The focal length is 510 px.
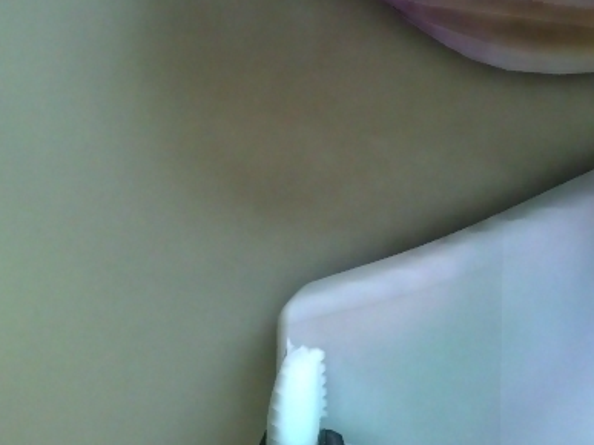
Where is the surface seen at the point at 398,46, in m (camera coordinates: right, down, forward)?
(0.021, -0.036, 0.102)

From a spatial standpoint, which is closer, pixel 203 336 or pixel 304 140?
pixel 304 140

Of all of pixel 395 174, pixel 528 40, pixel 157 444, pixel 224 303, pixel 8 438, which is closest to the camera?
pixel 528 40

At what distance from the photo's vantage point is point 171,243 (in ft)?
0.44

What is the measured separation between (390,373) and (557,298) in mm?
35

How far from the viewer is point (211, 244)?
130mm

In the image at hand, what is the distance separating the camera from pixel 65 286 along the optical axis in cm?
15.2

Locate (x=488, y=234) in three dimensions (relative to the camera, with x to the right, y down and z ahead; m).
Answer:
(0.035, 0.002, 0.090)

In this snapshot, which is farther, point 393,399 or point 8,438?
point 8,438

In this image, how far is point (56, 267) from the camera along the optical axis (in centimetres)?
15.2

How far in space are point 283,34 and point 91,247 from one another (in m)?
0.08

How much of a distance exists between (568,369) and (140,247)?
0.343 feet

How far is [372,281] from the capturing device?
0.332ft

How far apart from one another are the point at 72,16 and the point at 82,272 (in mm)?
70

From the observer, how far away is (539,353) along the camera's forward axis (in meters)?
0.09

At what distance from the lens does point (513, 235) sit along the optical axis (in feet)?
0.29

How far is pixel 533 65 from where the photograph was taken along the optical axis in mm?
91

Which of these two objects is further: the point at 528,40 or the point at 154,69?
the point at 154,69

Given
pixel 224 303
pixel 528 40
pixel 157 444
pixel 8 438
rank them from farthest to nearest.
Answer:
pixel 8 438, pixel 157 444, pixel 224 303, pixel 528 40

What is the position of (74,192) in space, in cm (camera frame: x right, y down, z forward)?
(-6.1, -0.8, 14.2)

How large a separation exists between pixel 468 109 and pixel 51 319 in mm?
133

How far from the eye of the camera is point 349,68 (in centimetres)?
10.7

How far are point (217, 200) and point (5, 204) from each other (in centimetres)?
7.1
